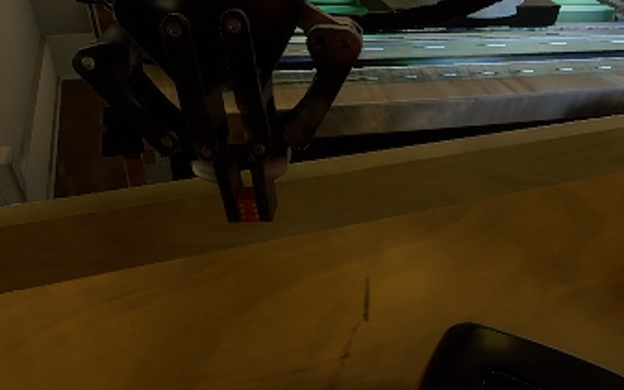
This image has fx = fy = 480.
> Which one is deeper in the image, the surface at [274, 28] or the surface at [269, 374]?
the surface at [274, 28]
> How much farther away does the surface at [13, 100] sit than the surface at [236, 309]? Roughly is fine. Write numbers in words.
one hundred twenty-three centimetres
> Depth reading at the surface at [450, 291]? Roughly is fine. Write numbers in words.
nineteen centimetres
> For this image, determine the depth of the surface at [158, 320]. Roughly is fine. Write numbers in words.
seventeen centimetres
